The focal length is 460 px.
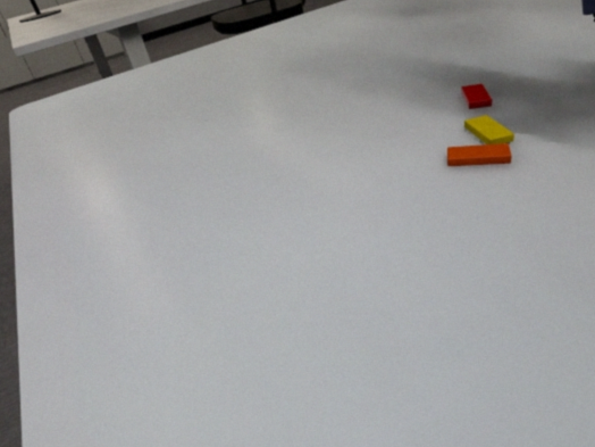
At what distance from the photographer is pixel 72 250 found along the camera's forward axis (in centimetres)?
34.9

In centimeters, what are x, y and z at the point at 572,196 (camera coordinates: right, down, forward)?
(17.0, -1.7, 28.5)

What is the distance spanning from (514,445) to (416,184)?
0.636 feet

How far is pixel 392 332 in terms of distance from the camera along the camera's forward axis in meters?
0.225

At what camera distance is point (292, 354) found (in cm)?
22.6

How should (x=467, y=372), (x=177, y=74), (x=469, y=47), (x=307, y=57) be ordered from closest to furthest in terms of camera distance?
(x=467, y=372) < (x=469, y=47) < (x=307, y=57) < (x=177, y=74)

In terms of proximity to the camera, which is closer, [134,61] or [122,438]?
[122,438]

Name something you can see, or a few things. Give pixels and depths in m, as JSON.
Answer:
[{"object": "yellow domino", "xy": [487, 126], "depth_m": 0.367}, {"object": "orange domino", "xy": [493, 152], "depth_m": 0.332}, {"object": "red domino", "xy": [471, 93], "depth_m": 0.427}]

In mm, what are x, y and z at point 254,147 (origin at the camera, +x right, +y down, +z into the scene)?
(-41, -73, 441)

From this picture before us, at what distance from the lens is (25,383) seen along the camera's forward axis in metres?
0.244

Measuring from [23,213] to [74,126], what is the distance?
0.232m

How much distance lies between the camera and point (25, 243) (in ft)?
1.220

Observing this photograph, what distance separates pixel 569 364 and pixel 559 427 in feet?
0.101

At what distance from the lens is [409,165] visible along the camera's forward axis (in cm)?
35.5

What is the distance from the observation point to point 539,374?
0.192 metres

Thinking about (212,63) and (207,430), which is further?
(212,63)

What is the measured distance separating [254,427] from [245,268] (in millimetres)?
109

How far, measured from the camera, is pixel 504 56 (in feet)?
1.684
